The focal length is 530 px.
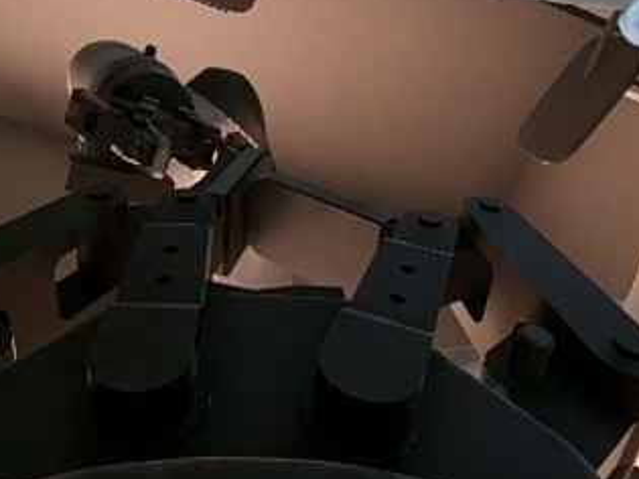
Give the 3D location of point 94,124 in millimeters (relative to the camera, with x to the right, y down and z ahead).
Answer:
(-149, -75, 322)

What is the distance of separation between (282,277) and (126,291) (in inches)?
23.03

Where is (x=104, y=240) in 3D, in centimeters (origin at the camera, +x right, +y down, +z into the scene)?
(-4.7, 0.0, 10.8)

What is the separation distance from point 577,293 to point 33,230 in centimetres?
9.8

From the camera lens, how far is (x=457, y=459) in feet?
0.215

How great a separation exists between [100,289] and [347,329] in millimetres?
68

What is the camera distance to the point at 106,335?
62 millimetres

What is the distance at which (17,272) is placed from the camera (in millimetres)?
87

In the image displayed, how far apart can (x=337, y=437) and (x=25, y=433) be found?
0.035 metres

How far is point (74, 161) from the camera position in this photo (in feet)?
1.311

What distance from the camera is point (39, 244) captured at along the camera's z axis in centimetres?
9.0

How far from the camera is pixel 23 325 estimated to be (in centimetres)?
9.2

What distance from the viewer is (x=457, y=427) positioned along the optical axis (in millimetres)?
70

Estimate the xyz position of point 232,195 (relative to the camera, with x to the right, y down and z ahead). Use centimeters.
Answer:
(-2.1, -1.1, 12.0)

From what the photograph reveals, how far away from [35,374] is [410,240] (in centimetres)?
7.1

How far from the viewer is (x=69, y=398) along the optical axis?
0.064 metres

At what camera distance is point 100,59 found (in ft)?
1.390
